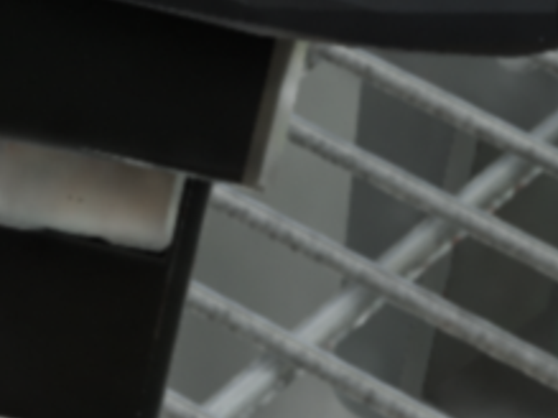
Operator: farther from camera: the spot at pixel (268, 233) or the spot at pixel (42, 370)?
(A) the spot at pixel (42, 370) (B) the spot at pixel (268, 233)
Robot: (B)
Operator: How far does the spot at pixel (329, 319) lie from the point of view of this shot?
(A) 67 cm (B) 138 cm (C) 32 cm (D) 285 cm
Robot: (A)
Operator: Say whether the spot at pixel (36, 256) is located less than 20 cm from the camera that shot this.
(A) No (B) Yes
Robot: (A)
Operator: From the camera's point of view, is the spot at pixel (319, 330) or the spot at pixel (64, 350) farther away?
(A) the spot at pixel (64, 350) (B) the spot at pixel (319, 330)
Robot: (B)
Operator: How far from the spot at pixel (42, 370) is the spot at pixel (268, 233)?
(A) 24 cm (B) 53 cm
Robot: (A)
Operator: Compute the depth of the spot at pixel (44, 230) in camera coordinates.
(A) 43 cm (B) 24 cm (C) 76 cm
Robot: (A)
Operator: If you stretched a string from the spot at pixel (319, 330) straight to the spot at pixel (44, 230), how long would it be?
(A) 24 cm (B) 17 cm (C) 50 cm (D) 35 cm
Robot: (A)
